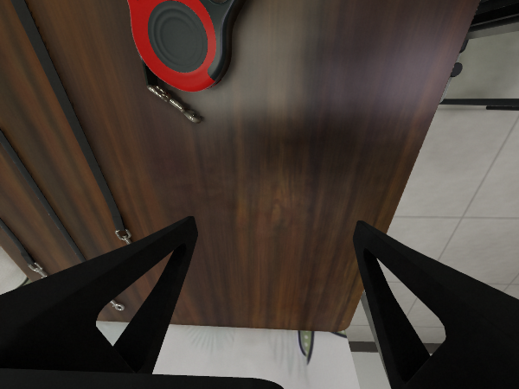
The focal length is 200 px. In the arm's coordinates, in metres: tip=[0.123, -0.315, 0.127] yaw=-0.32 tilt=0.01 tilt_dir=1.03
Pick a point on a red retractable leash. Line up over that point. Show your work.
Red retractable leash: pixel (178, 33)
Spot straight below the gripper: (278, 146)
Gap right in the picture ≈ -0.078 m
Gap up in the picture ≈ 0.101 m
Picture right, in the arm's axes = (cos(yaw), sin(yaw)) = (cos(-0.32), sin(-0.32)) = (0.949, -0.315)
Picture up, in the arm's axes = (-sin(yaw), cos(yaw)) = (0.315, 0.949)
Move = gap right × picture right + gap up × picture up = -0.078 × (0.949, -0.315) + 0.101 × (0.315, 0.949) = (-0.042, 0.120) m
New position = tip + move = (0.123, -0.315) + (-0.042, 0.120) = (0.081, -0.195) m
Distance to move = √((-0.042)² + 0.120²) = 0.127 m
Lined up already (within 0.02 m)? 0.127 ≥ 0.02, so no
